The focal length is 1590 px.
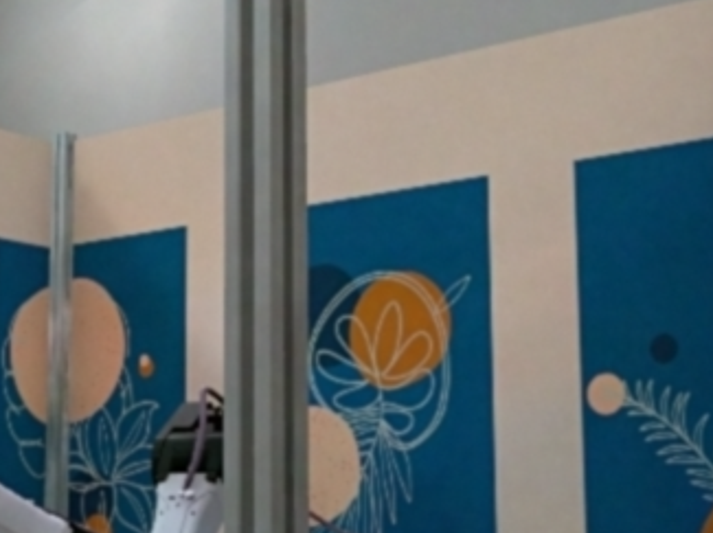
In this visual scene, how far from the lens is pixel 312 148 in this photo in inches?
92.77

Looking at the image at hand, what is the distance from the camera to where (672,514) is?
6.426 ft

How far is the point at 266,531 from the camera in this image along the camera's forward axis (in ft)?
3.208

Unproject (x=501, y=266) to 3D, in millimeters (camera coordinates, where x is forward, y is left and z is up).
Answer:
(2143, -191, 0)

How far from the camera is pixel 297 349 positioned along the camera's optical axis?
1017 mm

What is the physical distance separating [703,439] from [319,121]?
2.459 ft

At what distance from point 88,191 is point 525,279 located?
84.5 centimetres

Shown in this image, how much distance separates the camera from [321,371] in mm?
2292

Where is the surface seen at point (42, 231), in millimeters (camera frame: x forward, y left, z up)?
(2625, 523, 59)

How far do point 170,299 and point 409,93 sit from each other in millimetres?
517

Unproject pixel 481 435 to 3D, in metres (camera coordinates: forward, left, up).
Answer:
(2.126, -0.164, -0.224)

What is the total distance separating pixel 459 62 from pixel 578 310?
1.306 feet

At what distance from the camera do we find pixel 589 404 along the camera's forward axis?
6.700 ft

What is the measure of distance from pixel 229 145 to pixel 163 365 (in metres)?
1.470

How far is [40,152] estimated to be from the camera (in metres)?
2.641

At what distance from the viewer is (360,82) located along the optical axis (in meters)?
2.321

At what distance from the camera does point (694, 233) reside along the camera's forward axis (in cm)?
199.2
